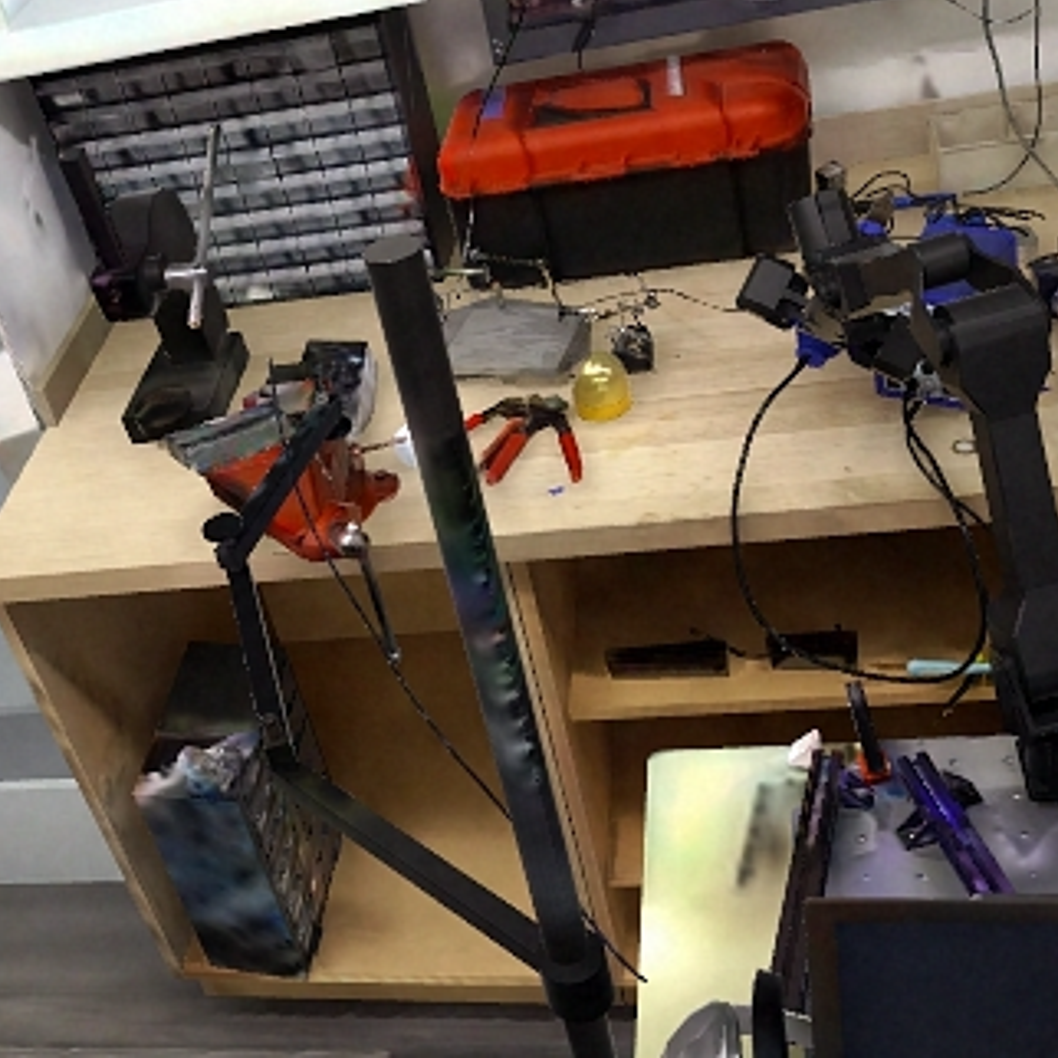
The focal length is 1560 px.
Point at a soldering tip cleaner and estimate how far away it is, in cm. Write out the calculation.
Position in the image: (606, 376)
Edge pixels: (593, 352), (607, 419)
Apparent size = √((607 − 593)² + (419 − 352)²) = 68 px
Physical size ≈ 8.0 cm
Depth = focal length × physical size / apparent size = 1560 × 8.0 / 68 = 183.5 cm
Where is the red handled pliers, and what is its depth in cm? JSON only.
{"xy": [537, 405], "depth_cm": 184.8}
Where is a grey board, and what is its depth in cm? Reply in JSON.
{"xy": [517, 349], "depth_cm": 191.6}
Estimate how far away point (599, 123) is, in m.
1.982
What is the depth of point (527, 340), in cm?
192.9
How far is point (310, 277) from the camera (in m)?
2.230
